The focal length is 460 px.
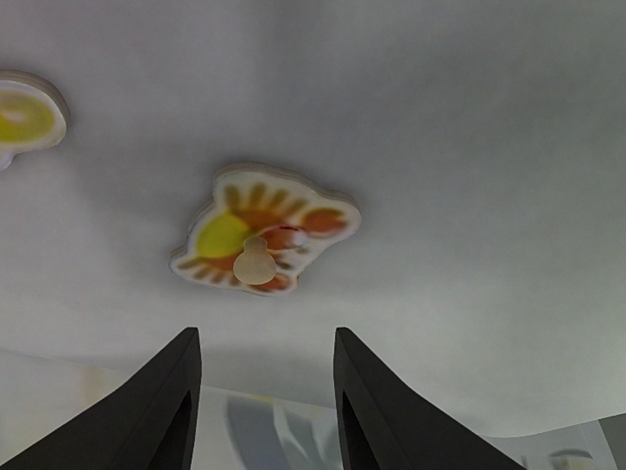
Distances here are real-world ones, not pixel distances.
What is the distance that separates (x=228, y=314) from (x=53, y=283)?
64 mm

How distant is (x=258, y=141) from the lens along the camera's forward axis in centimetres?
10.6

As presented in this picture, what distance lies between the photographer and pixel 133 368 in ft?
0.72

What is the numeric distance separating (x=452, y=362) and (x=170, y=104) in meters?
0.19

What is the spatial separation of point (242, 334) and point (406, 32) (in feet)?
0.46

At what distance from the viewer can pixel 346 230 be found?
130mm

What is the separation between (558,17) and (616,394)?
0.865 feet

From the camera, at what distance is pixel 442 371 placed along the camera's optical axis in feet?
0.79

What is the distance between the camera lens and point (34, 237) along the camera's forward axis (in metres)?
0.13

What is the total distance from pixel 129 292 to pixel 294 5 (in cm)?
11.8

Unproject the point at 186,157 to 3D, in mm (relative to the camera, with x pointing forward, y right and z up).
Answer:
(109, -31, 19)

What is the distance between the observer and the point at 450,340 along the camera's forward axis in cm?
20.7

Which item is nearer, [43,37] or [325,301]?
[43,37]

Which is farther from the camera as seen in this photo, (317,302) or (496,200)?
(317,302)

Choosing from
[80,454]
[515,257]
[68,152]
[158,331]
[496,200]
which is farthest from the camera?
[158,331]

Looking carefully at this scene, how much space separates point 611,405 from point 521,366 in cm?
10.6

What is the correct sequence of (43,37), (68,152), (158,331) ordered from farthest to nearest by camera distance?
(158,331) > (68,152) > (43,37)

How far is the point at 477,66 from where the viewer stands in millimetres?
95

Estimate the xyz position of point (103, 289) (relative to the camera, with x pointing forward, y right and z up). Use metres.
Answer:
(0.157, -0.075, -0.020)

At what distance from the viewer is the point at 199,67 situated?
0.293 ft

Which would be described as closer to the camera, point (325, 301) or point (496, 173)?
point (496, 173)

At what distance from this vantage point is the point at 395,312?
0.598 feet

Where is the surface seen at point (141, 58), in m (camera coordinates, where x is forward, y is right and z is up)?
(0.087, -0.034, 0.035)
